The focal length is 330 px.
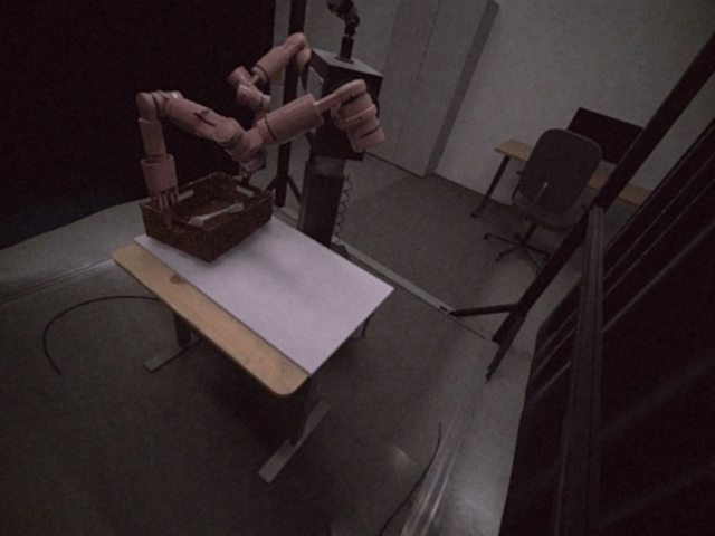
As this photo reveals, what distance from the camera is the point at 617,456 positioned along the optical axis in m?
0.877

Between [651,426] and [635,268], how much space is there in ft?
2.440

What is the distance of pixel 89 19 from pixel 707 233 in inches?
111.66

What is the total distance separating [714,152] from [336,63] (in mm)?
1534

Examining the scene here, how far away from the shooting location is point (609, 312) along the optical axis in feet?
4.553

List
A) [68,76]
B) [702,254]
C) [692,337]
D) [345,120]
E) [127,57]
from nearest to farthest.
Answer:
[345,120] → [692,337] → [702,254] → [68,76] → [127,57]

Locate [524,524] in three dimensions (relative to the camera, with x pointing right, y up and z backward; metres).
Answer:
(0.574, -0.882, -1.135)

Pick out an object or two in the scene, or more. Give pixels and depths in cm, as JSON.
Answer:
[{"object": "brown wicker basket", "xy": [218, 233], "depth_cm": 106.6}]

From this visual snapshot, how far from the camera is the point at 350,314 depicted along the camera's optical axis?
42.97 inches

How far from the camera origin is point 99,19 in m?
1.746

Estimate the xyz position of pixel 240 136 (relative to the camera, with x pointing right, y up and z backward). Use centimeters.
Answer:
(-27.8, 31.2, -78.5)

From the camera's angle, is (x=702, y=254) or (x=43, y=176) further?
(x=43, y=176)

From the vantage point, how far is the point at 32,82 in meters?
1.607

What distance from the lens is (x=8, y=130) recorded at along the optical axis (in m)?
1.606

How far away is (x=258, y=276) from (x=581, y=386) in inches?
36.85

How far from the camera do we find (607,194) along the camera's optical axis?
1.456m

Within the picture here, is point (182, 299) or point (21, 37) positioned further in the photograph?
point (21, 37)

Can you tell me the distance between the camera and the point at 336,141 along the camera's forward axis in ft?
3.681
